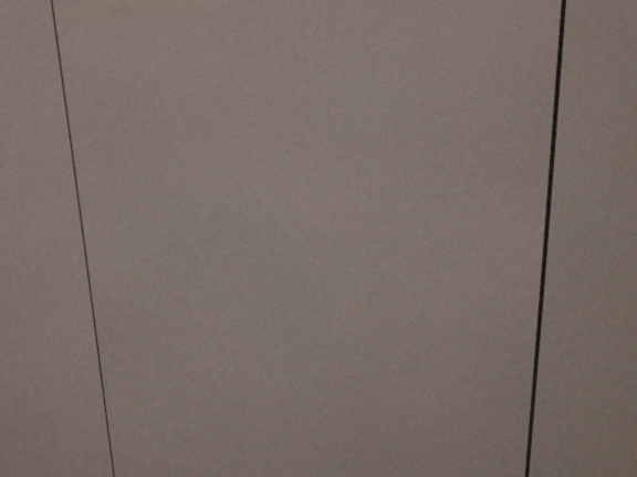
Find the depth of point <215, 236>. I need it in m. Answer: 1.66 meters
Let me know the depth of point <438, 279>. I need it in m. Answer: 1.66 meters
For the log: distance between point <215, 236> and point <565, 452> in m? Answer: 0.40 meters
how far is it point <438, 279> to point <12, 350>
I need it in m. Answer: 0.41 meters
From the camera's point of view, how much farther is point <265, 437> than point <302, 114> in m? Answer: 0.26 meters
Can you tell if point <12, 350> is more than 1 meter away from the camera? Answer: Yes
